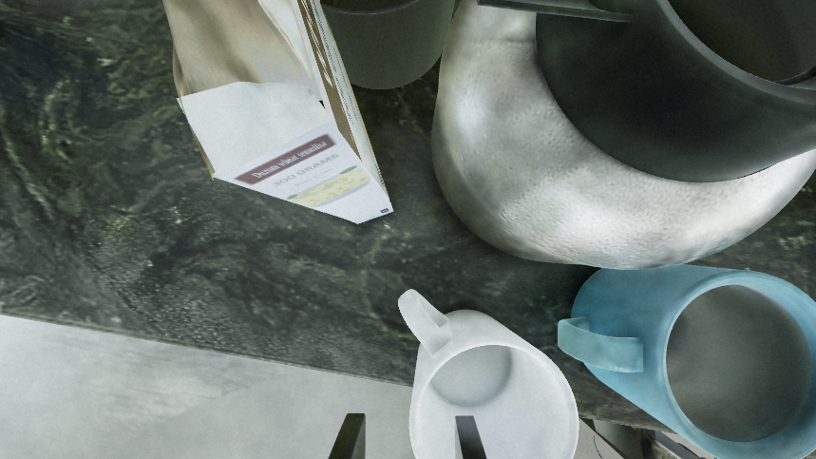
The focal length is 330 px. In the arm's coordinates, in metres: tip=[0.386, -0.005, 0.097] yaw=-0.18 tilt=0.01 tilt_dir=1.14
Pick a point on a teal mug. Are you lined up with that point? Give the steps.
Teal mug: at (702, 361)
Spot straight below the gripper: (411, 418)
Error right in the picture ≈ 0.174 m
Error up in the picture ≈ 0.004 m
Picture right, in the arm's axes = (cos(yaw), sin(yaw)) = (cos(-0.18), sin(-0.18)) = (0.984, -0.179)
Picture up, in the arm's axes = (-sin(yaw), cos(yaw)) = (0.179, 0.984)
Move = error right × picture right + error up × picture up = 0.174 × (0.984, -0.179) + 0.004 × (0.179, 0.984) = (0.172, -0.027) m
Goal = tip + move = (0.386, -0.005) + (0.172, -0.027) = (0.558, -0.032) m
Length of the move = √(0.172² + (-0.027)²) = 0.174 m
Lined up (within 0.02 m)? 0.174 ≥ 0.02, so no
